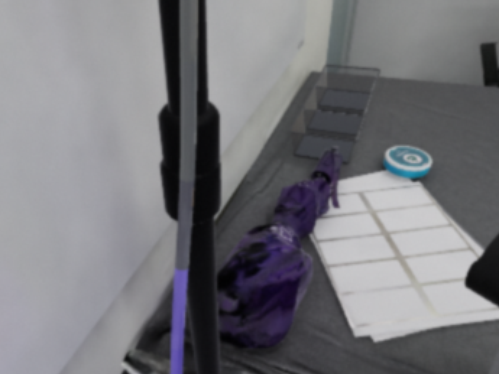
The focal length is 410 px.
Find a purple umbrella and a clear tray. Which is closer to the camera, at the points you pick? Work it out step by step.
Purple umbrella: pixel (258, 316), depth ≈ 45.9 cm
Clear tray: pixel (336, 126), depth ≈ 80.8 cm
Comparison: 45.9 < 80.8
Closer to the camera: purple umbrella
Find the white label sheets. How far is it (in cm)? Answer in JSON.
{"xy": [418, 273], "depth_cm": 54.9}
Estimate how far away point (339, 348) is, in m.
0.479
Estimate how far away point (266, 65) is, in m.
0.646
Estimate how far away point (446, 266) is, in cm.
55.5
